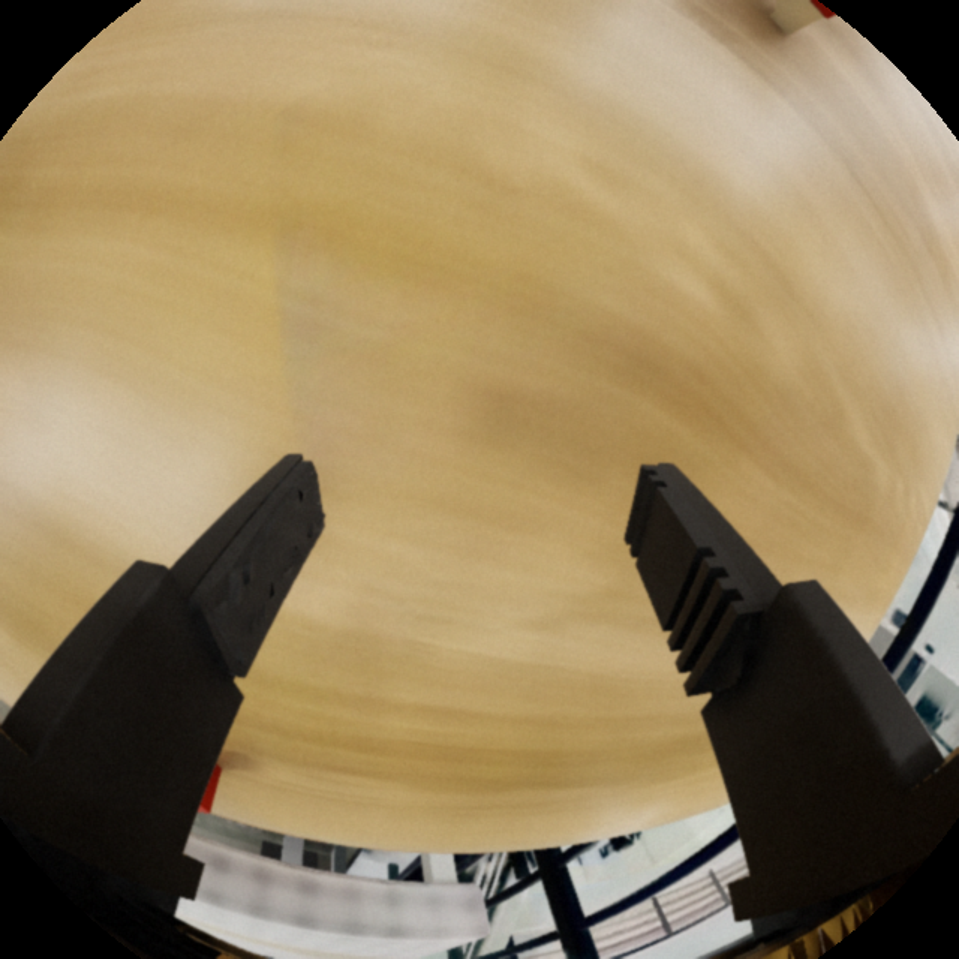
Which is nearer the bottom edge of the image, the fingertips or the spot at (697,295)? The fingertips are closer to the bottom edge than the spot at (697,295).
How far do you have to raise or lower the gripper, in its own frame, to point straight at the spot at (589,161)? Jog 79 mm up.
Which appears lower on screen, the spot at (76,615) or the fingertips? In the picture, the spot at (76,615) appears lower than the fingertips.
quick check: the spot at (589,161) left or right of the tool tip Right, as far as I can tell.
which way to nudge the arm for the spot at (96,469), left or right I'm going with left.
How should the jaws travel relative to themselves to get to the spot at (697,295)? You'd move 72 mm to the right, 38 mm up and 69 mm forward.
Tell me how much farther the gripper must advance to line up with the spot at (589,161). 68 mm.
